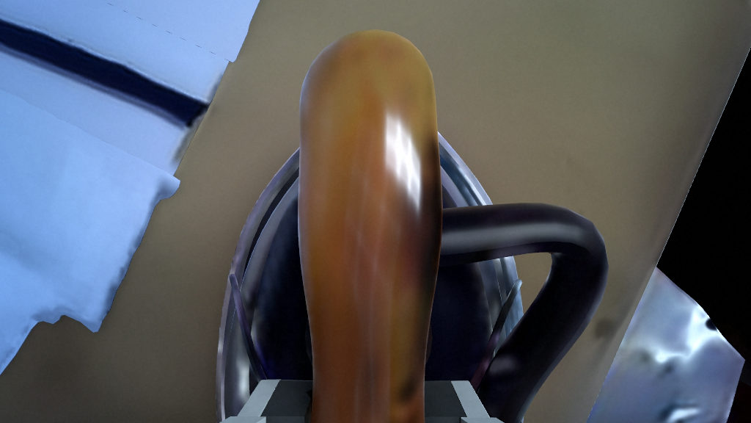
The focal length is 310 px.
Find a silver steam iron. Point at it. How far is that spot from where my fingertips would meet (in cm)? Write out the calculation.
Where the fingertips would meet: at (365, 403), depth: about 8.6 cm
Silver steam iron: at (388, 282), depth: about 5.8 cm
Ahead = object depth - fingertip depth = 5.8 - 8.6 = -2.8 cm
Right of the fingertips: about 0.5 cm
Down from the fingertips: about -3.9 cm
Straight-line distance = sqrt(ahead^2 + right^2 + down^2) = sqrt((-2.8)^2 + 0.5^2 + (-3.9)^2) = 4.8 cm
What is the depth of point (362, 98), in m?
0.062
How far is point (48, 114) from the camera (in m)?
0.208
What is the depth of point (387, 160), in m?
0.059
